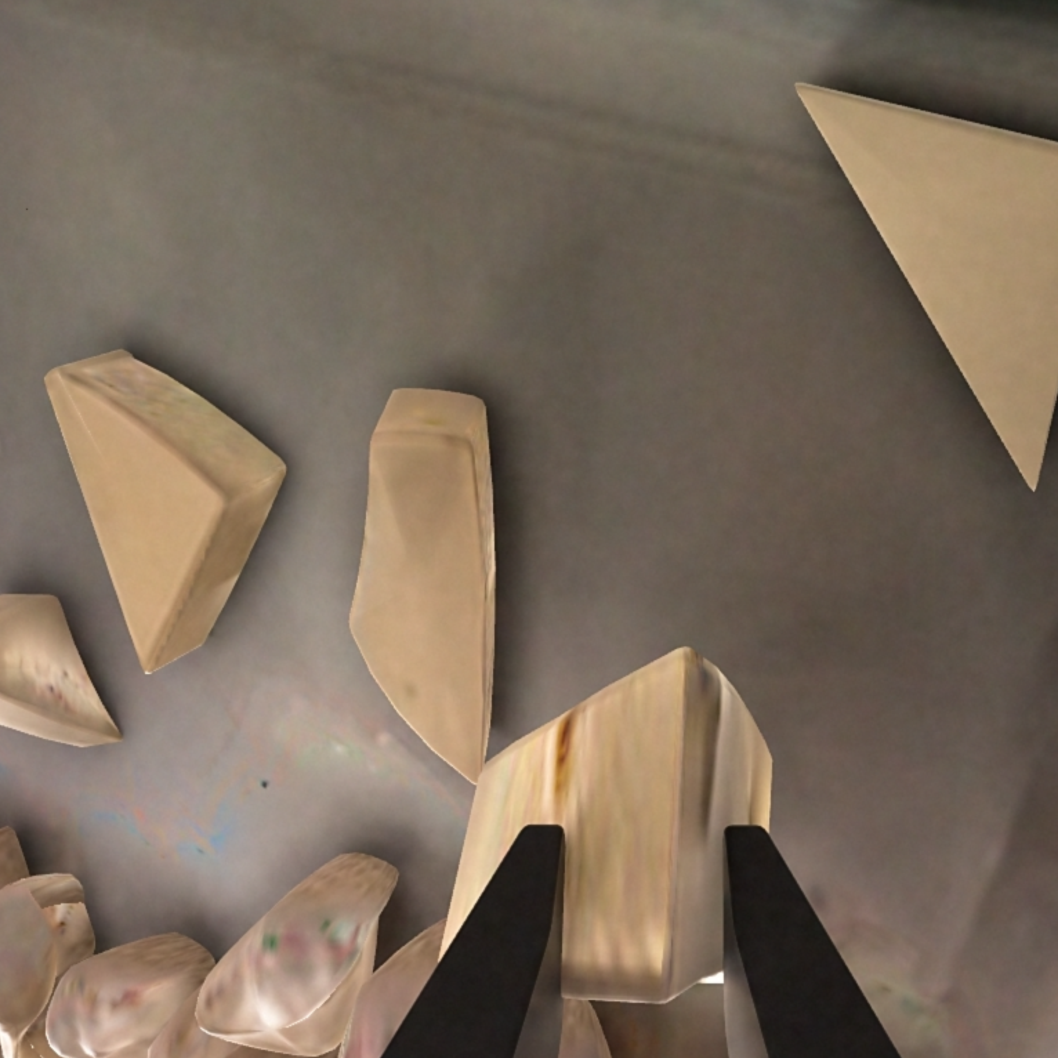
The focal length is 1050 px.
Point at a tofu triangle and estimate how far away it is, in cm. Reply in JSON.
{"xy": [177, 468], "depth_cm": 18.9}
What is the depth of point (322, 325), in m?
0.189
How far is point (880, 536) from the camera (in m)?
0.161
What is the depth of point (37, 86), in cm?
19.8
